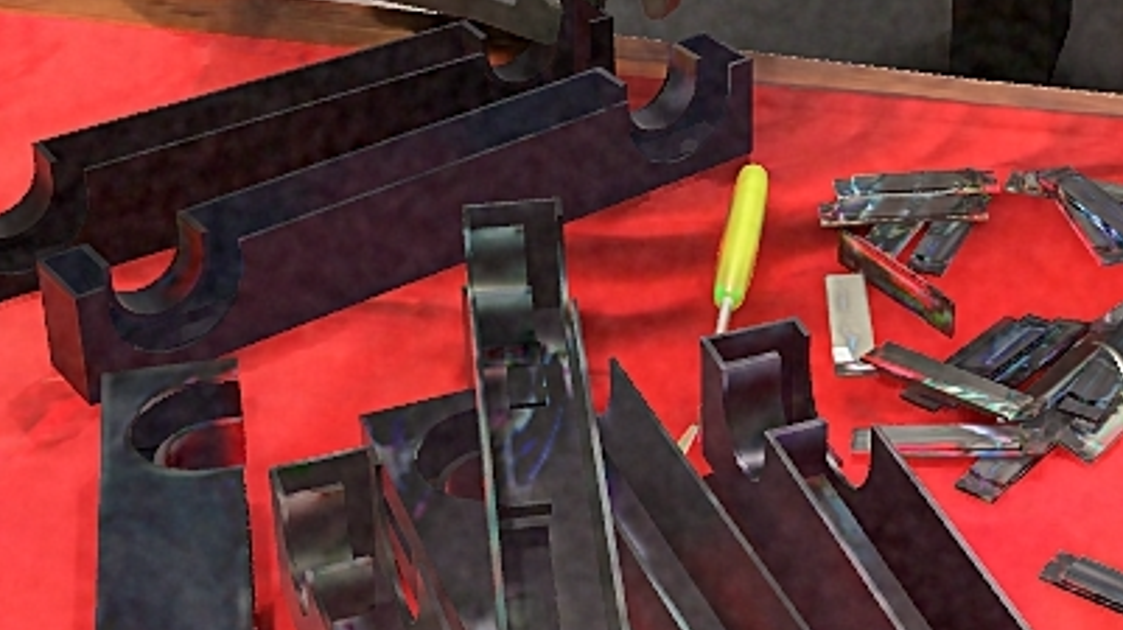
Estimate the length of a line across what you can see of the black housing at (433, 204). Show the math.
Real size: about 19.4 cm
Edges: (47, 338), (753, 94)
Size in the image = sqrt((753 - 47)^2 + (338 - 94)^2) = 747 px
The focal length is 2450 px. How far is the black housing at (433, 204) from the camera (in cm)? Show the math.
Distance from the camera = focal length * real size / size in the image = 2450 * 19.4 / 747 = 63.6 cm
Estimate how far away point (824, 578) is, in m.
0.451
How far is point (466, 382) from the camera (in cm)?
57.2
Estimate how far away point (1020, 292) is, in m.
0.610
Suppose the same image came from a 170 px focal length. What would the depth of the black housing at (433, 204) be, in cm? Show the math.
Distance from the camera = focal length * real size / size in the image = 170 * 19.4 / 747 = 4.4 cm
